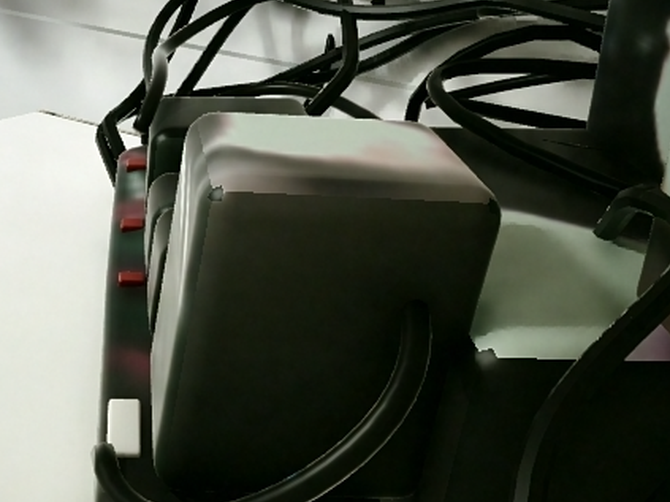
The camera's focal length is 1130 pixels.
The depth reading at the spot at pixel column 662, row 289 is 20.7 centimeters.
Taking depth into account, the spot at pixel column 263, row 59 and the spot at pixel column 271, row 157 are 34.3 centimeters apart.
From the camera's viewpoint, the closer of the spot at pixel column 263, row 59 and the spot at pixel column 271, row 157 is the spot at pixel column 271, row 157.
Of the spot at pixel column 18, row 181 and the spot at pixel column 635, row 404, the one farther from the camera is the spot at pixel column 18, row 181.
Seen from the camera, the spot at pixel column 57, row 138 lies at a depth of 59.8 centimeters.
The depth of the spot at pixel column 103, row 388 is 29.4 centimeters.
